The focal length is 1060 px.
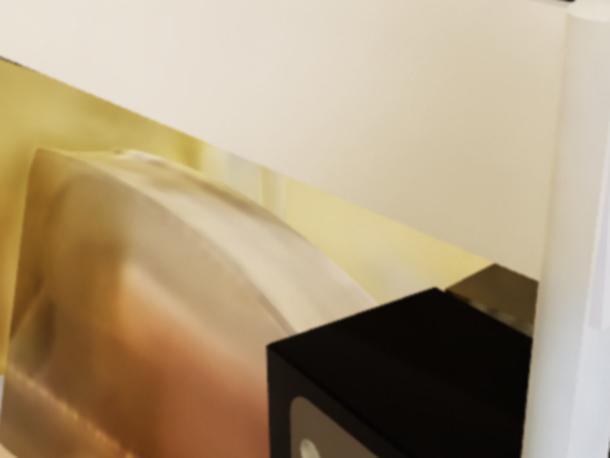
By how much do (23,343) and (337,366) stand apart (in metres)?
0.234

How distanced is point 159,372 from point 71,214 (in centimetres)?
8.3

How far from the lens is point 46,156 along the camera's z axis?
17.49 inches

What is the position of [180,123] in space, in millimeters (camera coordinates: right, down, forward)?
(-28, -23, 236)

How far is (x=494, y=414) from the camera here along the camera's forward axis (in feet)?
0.828

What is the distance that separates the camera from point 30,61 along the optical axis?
0.905 feet

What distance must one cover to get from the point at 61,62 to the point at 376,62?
106 millimetres

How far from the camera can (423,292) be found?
12.22 inches

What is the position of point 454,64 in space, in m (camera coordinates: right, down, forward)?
(0.025, -0.027, 0.177)

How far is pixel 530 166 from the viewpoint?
0.172m

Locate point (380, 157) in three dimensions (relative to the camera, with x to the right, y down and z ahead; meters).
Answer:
(0.014, -0.013, 0.195)

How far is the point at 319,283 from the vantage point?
0.373 m

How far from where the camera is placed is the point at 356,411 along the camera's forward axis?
255 mm

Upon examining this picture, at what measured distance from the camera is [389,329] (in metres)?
0.291

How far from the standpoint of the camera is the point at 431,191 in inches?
7.42

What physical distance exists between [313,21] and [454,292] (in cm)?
13.8

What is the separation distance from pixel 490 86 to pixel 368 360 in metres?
0.119
